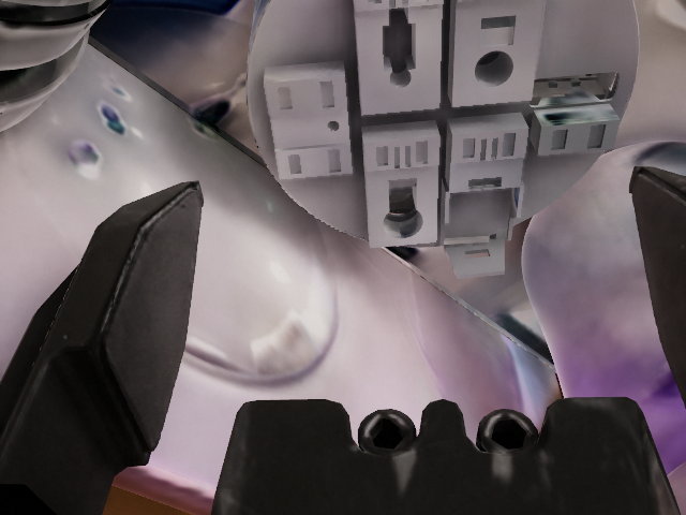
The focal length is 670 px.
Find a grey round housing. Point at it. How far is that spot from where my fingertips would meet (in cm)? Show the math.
Where the fingertips would meet: pixel (411, 182), depth: about 13.2 cm
Grey round housing: pixel (400, 78), depth: about 17.4 cm
Ahead = object depth - fingertip depth = 17.4 - 13.2 = 4.2 cm
Right of the fingertips: about 0.2 cm
Down from the fingertips: about -3.2 cm
Total distance = sqrt(ahead^2 + right^2 + down^2) = sqrt(4.2^2 + 0.2^2 + (-3.2)^2) = 5.3 cm
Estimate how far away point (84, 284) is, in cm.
9.5
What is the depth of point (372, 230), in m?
0.201
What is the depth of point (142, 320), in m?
0.101
